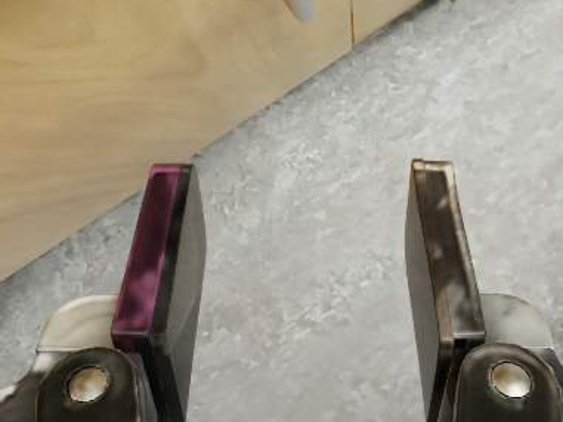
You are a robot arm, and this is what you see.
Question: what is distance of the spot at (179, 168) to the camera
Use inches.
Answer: approximately 5.0 in

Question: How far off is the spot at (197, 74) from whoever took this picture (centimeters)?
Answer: approximately 42.0 cm

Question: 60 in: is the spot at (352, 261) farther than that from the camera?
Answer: nope

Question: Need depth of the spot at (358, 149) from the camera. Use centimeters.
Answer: approximately 83.5 cm

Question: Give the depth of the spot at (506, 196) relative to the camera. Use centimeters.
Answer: approximately 82.4 cm

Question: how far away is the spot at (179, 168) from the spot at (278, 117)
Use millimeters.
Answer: approximately 721 mm

